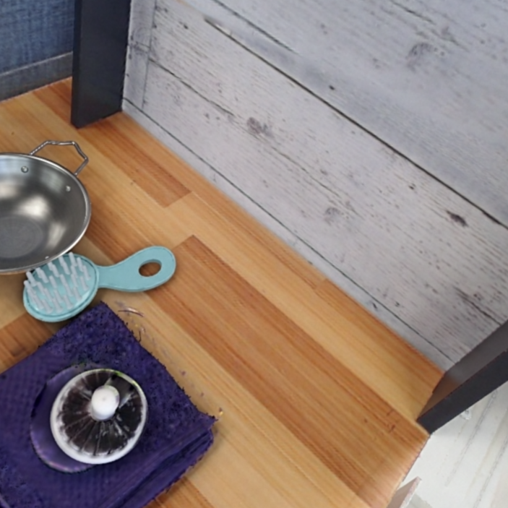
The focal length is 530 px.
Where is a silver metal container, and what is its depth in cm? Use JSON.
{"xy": [53, 214], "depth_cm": 35.7}
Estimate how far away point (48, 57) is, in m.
0.44
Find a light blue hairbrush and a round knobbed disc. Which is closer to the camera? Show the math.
Light blue hairbrush: pixel (50, 293), depth ≈ 30.9 cm
Round knobbed disc: pixel (95, 402), depth ≈ 24.7 cm
Depths: 24.7 < 30.9
Closer: round knobbed disc
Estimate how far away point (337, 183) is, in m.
0.34
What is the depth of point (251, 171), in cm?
38.4
